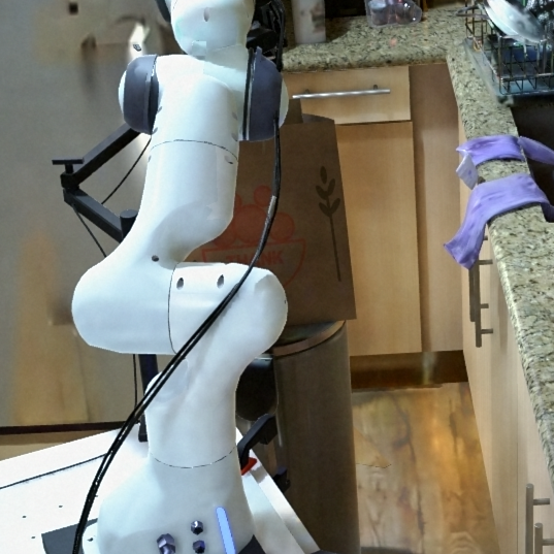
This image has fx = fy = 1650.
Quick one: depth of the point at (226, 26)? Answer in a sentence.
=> I'd estimate 2.12 meters.
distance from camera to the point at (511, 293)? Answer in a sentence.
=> I'd estimate 2.48 meters.
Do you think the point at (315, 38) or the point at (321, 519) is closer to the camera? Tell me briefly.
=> Looks like the point at (321, 519).
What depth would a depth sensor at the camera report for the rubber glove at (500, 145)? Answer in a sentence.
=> The camera is 2.91 meters from the rubber glove at (500, 145).
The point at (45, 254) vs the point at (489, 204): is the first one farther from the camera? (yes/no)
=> Yes.
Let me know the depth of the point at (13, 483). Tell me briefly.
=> Estimated at 2.31 meters.
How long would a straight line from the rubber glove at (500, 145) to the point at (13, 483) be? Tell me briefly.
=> Estimated: 1.10 meters.
